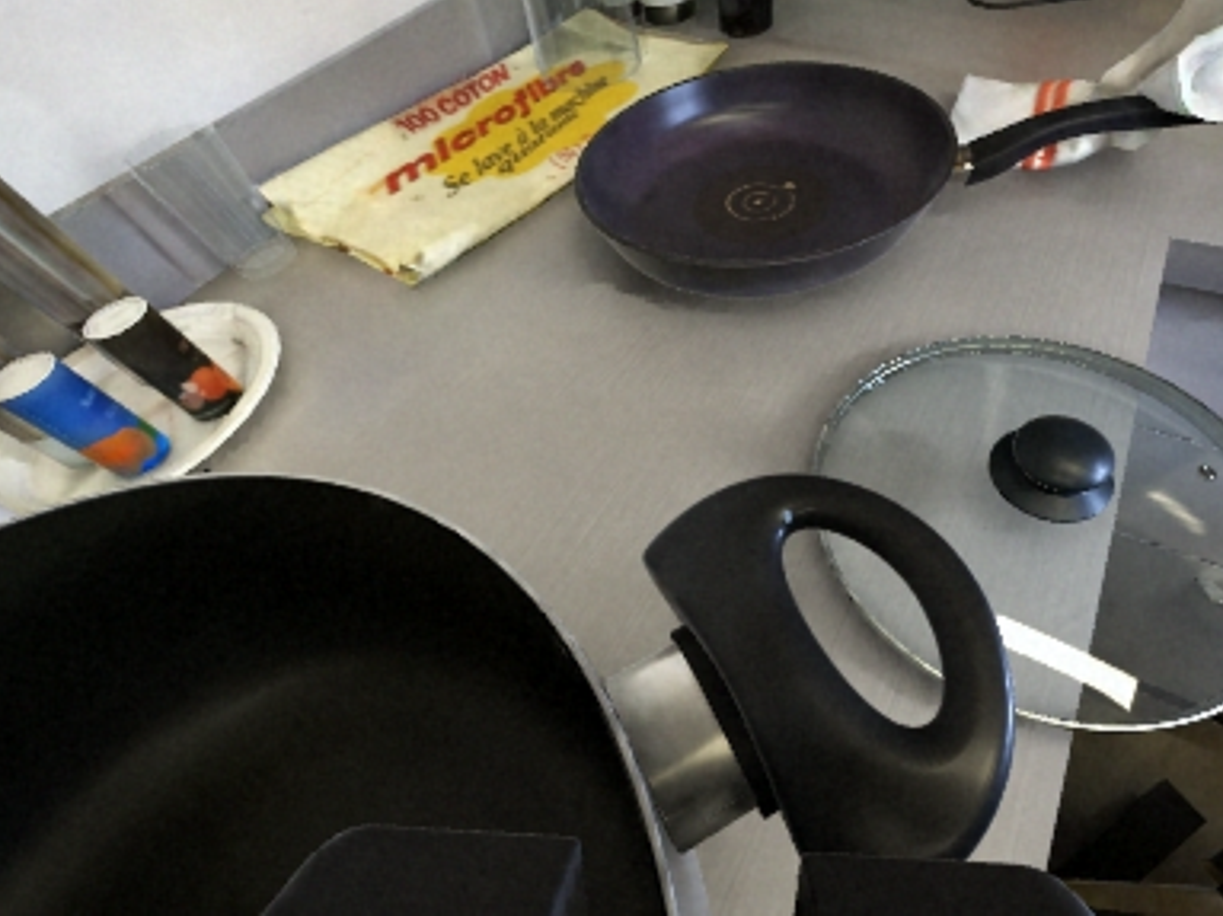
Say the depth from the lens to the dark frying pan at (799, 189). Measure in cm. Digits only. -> 52.8
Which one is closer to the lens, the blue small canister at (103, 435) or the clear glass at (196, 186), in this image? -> blue small canister
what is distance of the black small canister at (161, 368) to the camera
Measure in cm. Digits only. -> 41.2
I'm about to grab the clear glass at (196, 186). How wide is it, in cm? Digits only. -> 6.8
